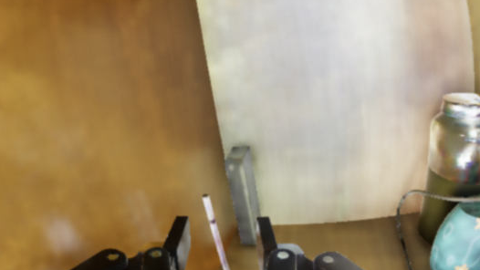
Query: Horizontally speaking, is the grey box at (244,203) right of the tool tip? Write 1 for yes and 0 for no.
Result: 1
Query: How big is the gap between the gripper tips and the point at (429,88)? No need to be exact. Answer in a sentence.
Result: The gap from the gripper tips to the point at (429,88) is around 0.27 m.
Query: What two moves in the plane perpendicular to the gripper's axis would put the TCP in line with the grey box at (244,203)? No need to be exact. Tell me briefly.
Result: It's 0.02 m right and 0.05 m down.
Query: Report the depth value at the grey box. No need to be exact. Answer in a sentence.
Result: From where the picture was taken, the grey box is about 0.29 m away.
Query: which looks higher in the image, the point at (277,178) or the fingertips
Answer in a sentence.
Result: The point at (277,178) is higher in the image.
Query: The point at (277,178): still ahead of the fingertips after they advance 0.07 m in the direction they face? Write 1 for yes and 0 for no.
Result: 1
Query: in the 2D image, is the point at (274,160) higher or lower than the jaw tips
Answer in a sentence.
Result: In the 2D image, the point at (274,160) appears higher than the jaw tips.
